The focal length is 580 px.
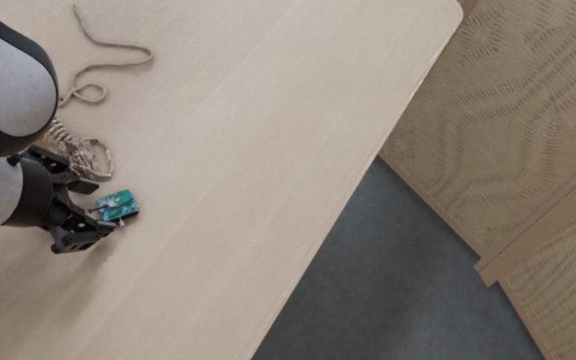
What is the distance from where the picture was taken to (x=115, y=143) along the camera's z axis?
824 millimetres

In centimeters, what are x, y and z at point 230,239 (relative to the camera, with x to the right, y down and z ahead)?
(-7.9, 8.1, 79.3)

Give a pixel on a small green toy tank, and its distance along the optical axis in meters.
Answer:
(127,206), 0.760 meters

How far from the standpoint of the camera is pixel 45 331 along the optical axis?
68.1 centimetres

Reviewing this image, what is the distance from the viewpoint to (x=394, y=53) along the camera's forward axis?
1.04 m

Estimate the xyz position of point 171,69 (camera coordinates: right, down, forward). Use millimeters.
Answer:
(-184, -174, 910)

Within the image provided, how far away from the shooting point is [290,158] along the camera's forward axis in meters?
0.88

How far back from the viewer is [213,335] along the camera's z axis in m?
0.72

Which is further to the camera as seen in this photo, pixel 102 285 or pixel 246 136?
pixel 246 136

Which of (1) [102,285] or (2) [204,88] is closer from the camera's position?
(1) [102,285]

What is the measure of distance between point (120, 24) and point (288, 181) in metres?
0.38

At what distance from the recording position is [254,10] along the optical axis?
39.95 inches

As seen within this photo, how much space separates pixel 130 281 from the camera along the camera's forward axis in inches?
28.85

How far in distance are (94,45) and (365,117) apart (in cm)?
44.5

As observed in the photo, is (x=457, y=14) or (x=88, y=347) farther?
(x=457, y=14)

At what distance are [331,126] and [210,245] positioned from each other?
0.29 m

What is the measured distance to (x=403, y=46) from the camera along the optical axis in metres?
1.06

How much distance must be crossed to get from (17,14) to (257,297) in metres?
0.57
